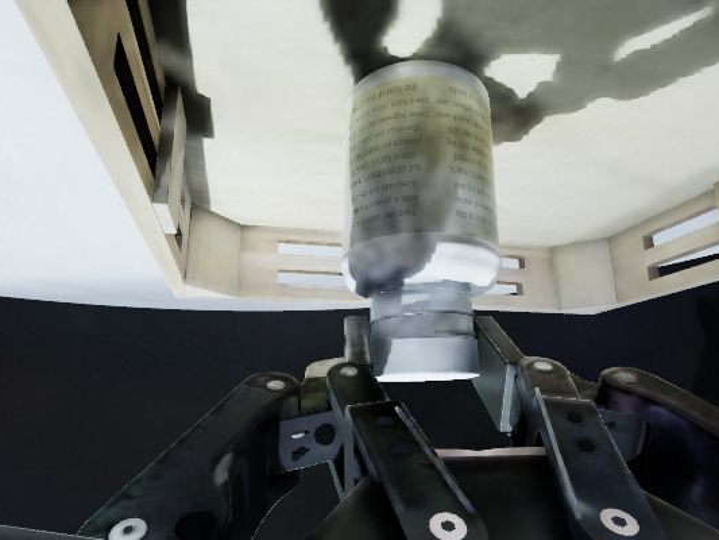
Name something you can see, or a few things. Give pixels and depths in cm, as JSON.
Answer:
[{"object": "bottle", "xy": [418, 199], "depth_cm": 15.3}, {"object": "white cap", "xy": [408, 358], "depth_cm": 14.8}]

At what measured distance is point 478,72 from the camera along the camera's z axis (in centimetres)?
17.7

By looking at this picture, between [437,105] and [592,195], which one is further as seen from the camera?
[592,195]

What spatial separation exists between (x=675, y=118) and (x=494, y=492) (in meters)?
0.191

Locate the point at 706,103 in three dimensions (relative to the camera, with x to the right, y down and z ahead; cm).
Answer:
(13.8, -6.6, 19.7)

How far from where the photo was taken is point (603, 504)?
76 mm

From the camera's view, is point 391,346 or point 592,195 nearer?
point 391,346

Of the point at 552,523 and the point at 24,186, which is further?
the point at 24,186

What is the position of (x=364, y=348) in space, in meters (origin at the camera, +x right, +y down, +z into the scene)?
(0.002, 0.023, 0.142)

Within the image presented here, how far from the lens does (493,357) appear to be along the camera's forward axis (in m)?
0.146

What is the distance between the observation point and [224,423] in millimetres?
102

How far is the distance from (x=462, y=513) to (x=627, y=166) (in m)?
0.229

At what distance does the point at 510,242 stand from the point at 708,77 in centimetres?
18.7

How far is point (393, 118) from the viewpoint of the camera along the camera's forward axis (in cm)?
16.3

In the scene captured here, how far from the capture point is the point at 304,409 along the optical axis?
0.388 ft

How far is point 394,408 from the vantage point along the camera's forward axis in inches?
3.98

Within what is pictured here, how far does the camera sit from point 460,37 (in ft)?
0.526

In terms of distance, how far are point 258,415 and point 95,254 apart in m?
0.340
